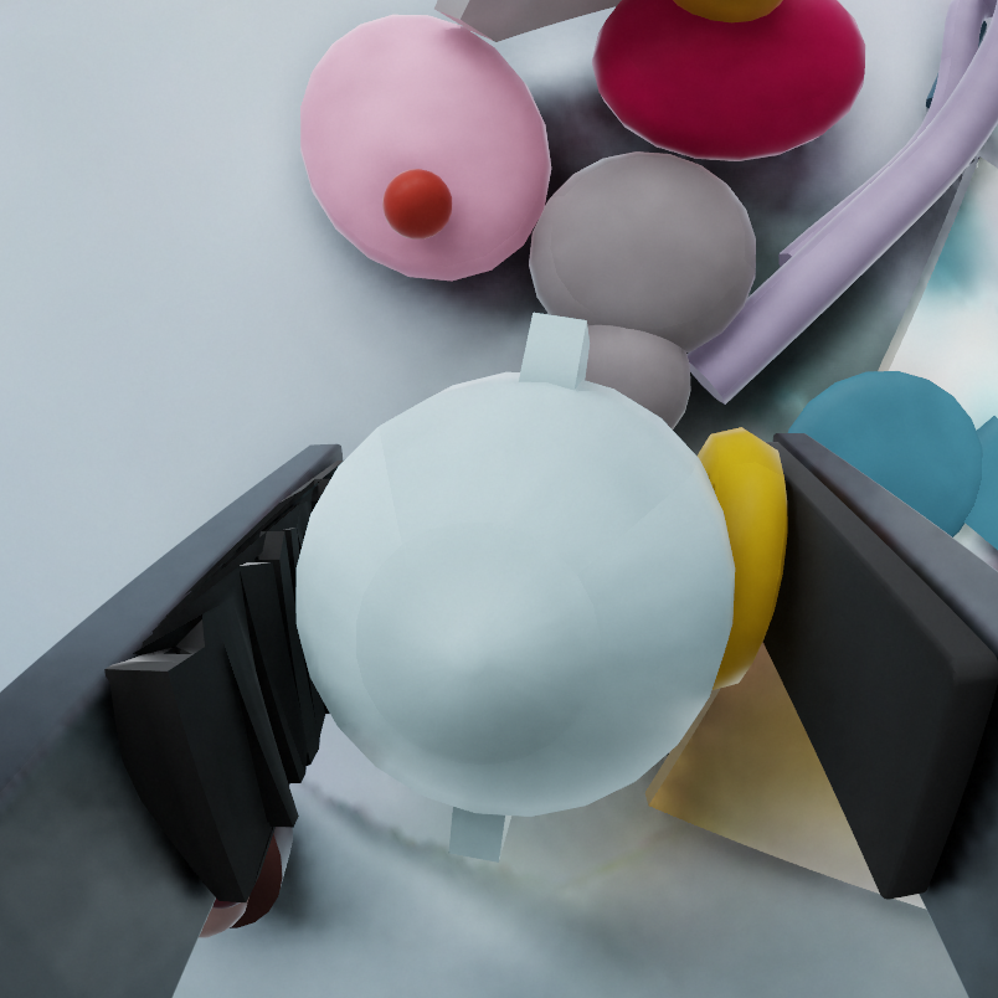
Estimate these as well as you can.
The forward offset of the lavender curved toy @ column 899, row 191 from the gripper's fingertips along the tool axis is 38 mm.
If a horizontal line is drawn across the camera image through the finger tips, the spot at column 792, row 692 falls below it.
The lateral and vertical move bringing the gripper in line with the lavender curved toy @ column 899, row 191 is 56 mm right and 43 mm up.
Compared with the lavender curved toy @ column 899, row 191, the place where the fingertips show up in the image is lower.
